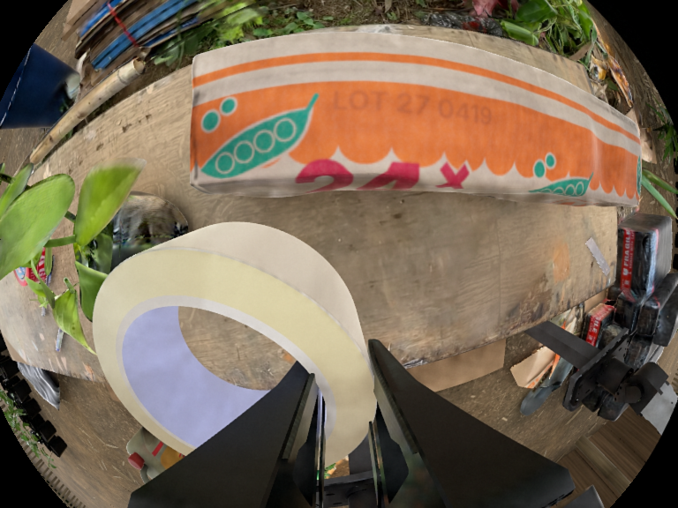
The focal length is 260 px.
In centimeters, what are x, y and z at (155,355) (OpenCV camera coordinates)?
(-8.1, 4.5, 8.7)

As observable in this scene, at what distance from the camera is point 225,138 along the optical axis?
0.372 feet

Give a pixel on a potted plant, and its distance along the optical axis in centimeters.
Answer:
(103, 208), 10.7 centimeters

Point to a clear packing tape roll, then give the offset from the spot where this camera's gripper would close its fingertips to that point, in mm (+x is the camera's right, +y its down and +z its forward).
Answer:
(151,378), offset (-81, 15, -13)

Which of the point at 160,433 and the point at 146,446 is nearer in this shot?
the point at 160,433

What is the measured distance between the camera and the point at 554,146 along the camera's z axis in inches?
4.57

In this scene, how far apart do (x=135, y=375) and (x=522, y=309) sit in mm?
345

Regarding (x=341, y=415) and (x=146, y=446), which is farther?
(x=146, y=446)

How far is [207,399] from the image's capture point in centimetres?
10.3

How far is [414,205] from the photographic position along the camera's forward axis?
222 millimetres

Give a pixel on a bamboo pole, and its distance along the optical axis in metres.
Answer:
(99, 93), 0.313 metres

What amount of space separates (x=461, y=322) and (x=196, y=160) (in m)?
0.27

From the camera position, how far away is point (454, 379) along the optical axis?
1.905ft

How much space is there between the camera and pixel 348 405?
0.07 m

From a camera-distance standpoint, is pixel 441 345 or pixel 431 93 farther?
pixel 441 345

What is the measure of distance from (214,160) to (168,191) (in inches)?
5.61

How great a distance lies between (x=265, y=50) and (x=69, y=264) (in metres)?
0.38

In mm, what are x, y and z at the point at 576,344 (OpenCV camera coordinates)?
(515, 196, 359)

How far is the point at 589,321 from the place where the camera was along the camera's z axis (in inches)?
22.12

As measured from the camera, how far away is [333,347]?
64mm
